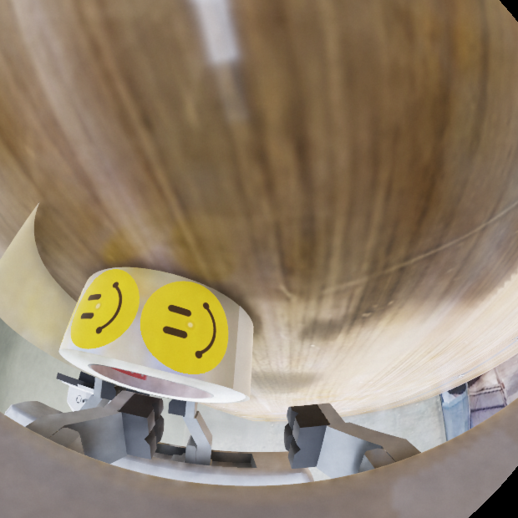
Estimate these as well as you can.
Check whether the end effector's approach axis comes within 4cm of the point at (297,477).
no
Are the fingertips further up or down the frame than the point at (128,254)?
down
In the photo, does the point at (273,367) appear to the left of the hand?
no
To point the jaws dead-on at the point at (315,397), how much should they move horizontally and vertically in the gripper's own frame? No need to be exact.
right 9cm and down 9cm
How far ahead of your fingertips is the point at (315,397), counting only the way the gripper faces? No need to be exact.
18cm
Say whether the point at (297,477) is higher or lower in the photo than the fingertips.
lower
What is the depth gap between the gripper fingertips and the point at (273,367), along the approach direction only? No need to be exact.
6cm
